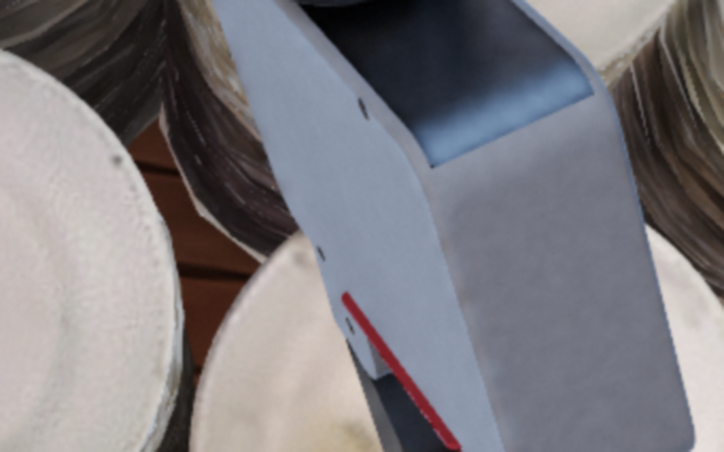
nearer item, the spot at pixel (13, 64) vs the spot at pixel (223, 79)	the spot at pixel (13, 64)
distance from the spot at pixel (175, 88) to the spot at pixel (13, 64)	0.327 m
Euclidean the spot at pixel (308, 412)–the spot at pixel (470, 117)	0.481 m
farthest of the spot at pixel (308, 412) and the spot at pixel (470, 117)	the spot at pixel (308, 412)
the spot at pixel (5, 298) z-depth	0.951 m
estimated depth of the spot at pixel (652, 83)	1.164 m
distance from camera to the spot at pixel (175, 88)	1.269 m
the spot at pixel (5, 298)–the spot at pixel (652, 83) distance	0.376 m
